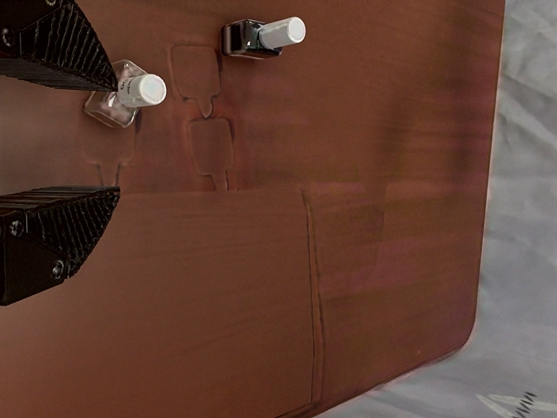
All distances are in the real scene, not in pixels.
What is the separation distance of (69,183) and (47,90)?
56mm

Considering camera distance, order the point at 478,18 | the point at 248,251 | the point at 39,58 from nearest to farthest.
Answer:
1. the point at 39,58
2. the point at 248,251
3. the point at 478,18

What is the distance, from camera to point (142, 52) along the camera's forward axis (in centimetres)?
30.6

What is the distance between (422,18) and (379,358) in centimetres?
37.2

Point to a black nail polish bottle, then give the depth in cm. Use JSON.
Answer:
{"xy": [243, 44], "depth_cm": 31.8}

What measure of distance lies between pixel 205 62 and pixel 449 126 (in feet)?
1.10

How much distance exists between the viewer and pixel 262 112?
375 mm

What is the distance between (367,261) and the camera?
48.7 cm

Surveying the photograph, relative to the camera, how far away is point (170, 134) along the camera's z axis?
12.85 inches

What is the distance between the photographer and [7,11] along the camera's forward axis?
0.386ft

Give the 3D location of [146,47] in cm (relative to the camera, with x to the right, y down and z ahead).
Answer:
(-8.7, -10.6, 30.7)

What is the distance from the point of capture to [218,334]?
0.38 metres

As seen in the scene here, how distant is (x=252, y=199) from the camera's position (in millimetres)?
379

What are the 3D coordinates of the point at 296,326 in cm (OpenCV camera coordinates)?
(1.7, 10.9, 43.1)

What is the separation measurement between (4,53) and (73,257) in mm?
68

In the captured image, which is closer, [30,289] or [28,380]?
[30,289]

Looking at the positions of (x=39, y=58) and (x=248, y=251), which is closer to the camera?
(x=39, y=58)

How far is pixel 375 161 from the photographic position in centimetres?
47.4
